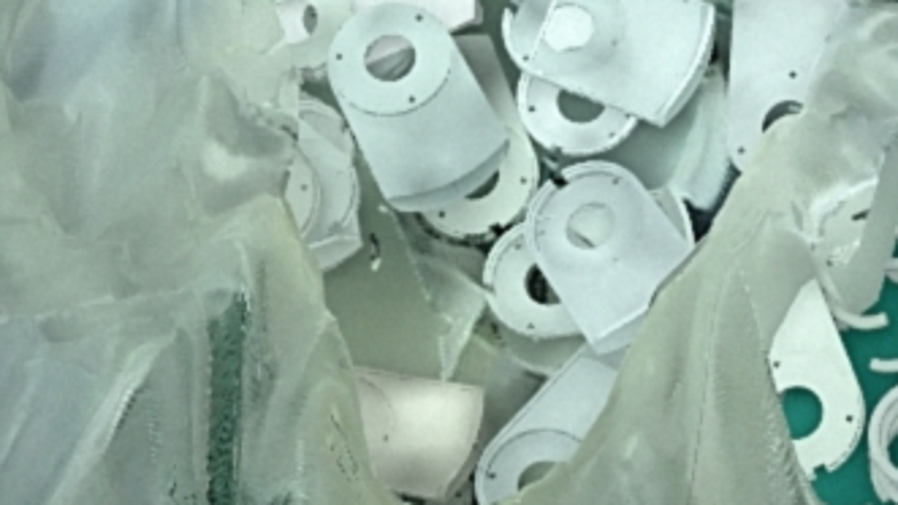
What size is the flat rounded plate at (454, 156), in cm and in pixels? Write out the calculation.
Real size ~ 8.9 cm
Edges: (369, 14), (461, 197)
Size in pixels = sqrt((461 - 369)**2 + (197 - 14)**2) = 205 px
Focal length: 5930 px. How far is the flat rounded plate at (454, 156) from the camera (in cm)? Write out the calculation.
Distance from the camera = focal length * real size / size in pixels = 5930 * 8.9 / 205 = 257.4 cm
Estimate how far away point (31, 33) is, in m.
2.446
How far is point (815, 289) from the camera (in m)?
2.430
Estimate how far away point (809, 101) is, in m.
2.424
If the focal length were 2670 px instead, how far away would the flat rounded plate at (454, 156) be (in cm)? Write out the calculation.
Distance from the camera = focal length * real size / size in pixels = 2670 * 8.9 / 205 = 115.9 cm
